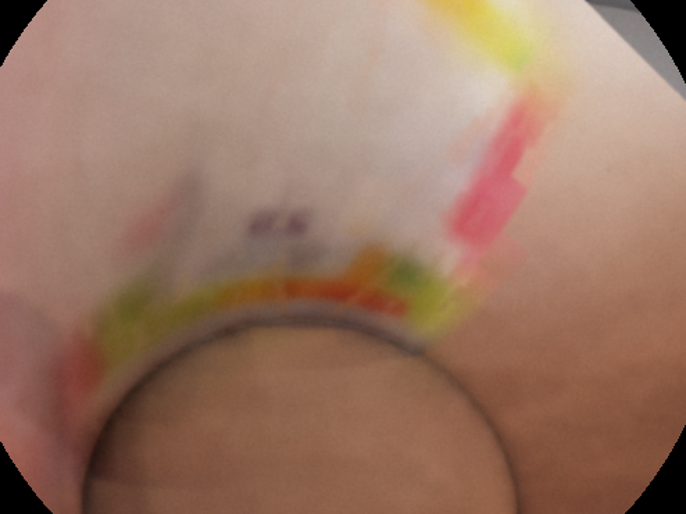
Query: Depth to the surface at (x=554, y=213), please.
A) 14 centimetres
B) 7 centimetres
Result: A) 14 centimetres
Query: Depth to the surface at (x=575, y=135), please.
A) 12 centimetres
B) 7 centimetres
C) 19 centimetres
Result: A) 12 centimetres
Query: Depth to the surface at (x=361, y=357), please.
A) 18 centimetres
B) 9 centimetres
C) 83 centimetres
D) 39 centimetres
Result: A) 18 centimetres
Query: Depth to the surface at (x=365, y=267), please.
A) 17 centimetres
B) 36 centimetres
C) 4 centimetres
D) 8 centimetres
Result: A) 17 centimetres
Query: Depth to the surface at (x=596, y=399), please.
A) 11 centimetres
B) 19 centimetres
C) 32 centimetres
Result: A) 11 centimetres
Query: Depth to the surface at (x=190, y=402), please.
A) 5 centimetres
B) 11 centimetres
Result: B) 11 centimetres
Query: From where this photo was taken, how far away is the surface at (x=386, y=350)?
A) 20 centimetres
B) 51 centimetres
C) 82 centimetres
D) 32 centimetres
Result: A) 20 centimetres
